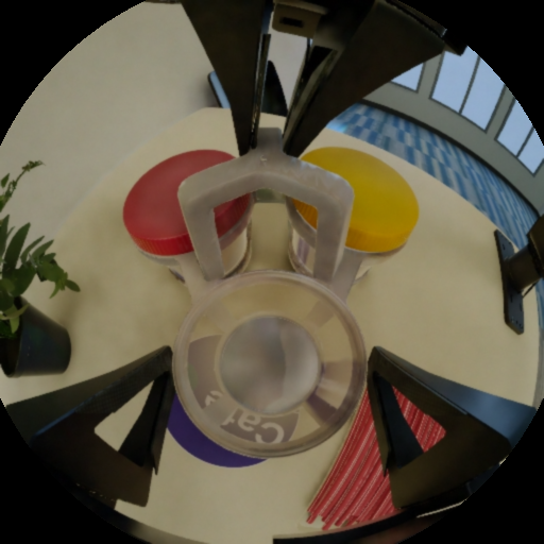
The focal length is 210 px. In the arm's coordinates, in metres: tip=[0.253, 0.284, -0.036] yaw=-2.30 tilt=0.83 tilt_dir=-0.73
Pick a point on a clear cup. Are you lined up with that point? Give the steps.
Clear cup: at (286, 367)
Going straight down, the gripper lands at: (270, 364)
Gap right in the image ≈ 0.012 m
Gap up in the image ≈ -0.003 m
Image right, in the arm's axes = (cos(yaw), sin(yaw)) = (cos(-2.30), sin(-2.30)) = (-0.666, -0.746)
Image up, in the arm's axes = (-sin(yaw), cos(yaw)) = (0.746, -0.666)
Move = gap right · image right + gap up · image up = 0.012 · (-0.666, -0.746) + (-0.003) · (0.746, -0.666) = (-0.010, -0.007) m
Goal = tip + move = (0.253, 0.284) + (-0.010, -0.007) = (0.243, 0.277) m
Length of the move = √((-0.010)² + (-0.007)²) = 0.012 m
Lined up (within 0.02 m)? 0.012 < 0.02, so yes
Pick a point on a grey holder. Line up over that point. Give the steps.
Grey holder: at (290, 177)
Going straight down, the gripper lands at: (270, 364)
Gap right in the image ≈ 0.007 m
Gap up in the image ≈ 0.056 m
Image right, in the arm's axes = (cos(yaw), sin(yaw)) = (cos(-2.30), sin(-2.30)) = (-0.666, -0.746)
Image up, in the arm's axes = (-sin(yaw), cos(yaw)) = (0.746, -0.666)
Move = gap right · image right + gap up · image up = 0.007 · (-0.666, -0.746) + 0.056 · (0.746, -0.666) = (0.037, -0.043) m
Goal = tip + move = (0.253, 0.284) + (0.037, -0.043) = (0.290, 0.241) m
Length of the move = √(0.037² + (-0.043)²) = 0.057 m
Lined up already (within 0.02 m)? 0.057 ≥ 0.02, so no
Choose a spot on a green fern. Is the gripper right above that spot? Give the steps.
Green fern: at (57, 343)
Going straight down, the gripper lands at: (270, 364)
Gap right in the image ≈ -0.225 m
Gap up in the image ≈ -0.016 m (measured in the arm's xy plane; from this camera angle, the point appears above the landing spot)
Image right, in the arm's axes = (cos(yaw), sin(yaw)) = (cos(-2.30), sin(-2.30)) = (-0.666, -0.746)
Image up, in the arm's axes = (-sin(yaw), cos(yaw)) = (0.746, -0.666)
Move = gap right · image right + gap up · image up = -0.225 · (-0.666, -0.746) + (-0.016) · (0.746, -0.666) = (0.138, 0.179) m
Goal = tip + move = (0.253, 0.284) + (0.138, 0.179) = (0.391, 0.463) m
Length of the move = √(0.138² + 0.179²) = 0.226 m
Lined up (within 0.02 m)? 0.226 ≥ 0.02, so no
